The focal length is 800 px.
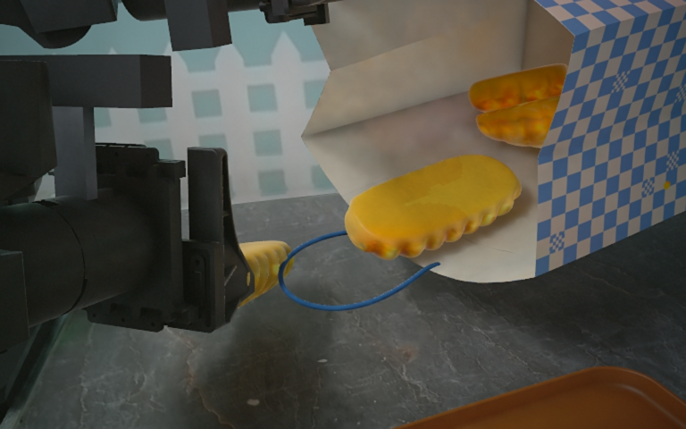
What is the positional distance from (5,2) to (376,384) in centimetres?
33.3

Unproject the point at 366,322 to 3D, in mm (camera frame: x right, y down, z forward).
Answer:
(17, 79, 589)

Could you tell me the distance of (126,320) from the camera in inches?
17.53

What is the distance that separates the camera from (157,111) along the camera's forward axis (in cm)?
86.8

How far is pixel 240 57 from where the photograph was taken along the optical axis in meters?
0.851

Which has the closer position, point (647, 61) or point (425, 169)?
point (647, 61)

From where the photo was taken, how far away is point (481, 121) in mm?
670

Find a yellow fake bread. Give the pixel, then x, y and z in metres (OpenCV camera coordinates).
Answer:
(484, 180), at (0.105, -0.025, 0.593)

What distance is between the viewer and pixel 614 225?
1.623ft

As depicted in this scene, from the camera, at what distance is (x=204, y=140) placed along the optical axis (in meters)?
0.885

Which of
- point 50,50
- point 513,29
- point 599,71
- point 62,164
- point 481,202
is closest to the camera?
point 62,164

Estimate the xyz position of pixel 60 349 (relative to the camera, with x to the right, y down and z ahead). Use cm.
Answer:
(-20.9, 9.9, 59.2)

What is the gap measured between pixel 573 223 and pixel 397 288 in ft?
0.418

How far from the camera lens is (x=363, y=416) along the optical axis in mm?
491

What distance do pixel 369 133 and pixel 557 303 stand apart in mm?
210

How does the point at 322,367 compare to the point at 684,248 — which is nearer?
the point at 322,367

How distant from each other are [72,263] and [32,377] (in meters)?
0.242

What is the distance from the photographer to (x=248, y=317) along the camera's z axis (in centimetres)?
60.9
